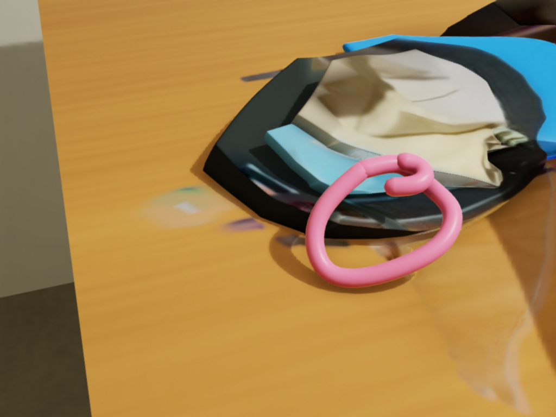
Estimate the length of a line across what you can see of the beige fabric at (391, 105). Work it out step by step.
Real span ≈ 15.0 cm
Edges: (318, 84), (494, 136)
Apparent span = √((494 − 318)² + (136 − 84)²) = 184 px
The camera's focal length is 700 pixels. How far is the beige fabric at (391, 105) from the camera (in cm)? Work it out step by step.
Depth = focal length × real span / apparent span = 700 × 15.0 / 184 = 57.1 cm
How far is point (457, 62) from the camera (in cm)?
61.1
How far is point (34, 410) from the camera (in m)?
1.314
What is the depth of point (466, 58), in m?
0.609
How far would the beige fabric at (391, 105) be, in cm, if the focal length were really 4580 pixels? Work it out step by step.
Depth = focal length × real span / apparent span = 4580 × 15.0 / 184 = 373.4 cm
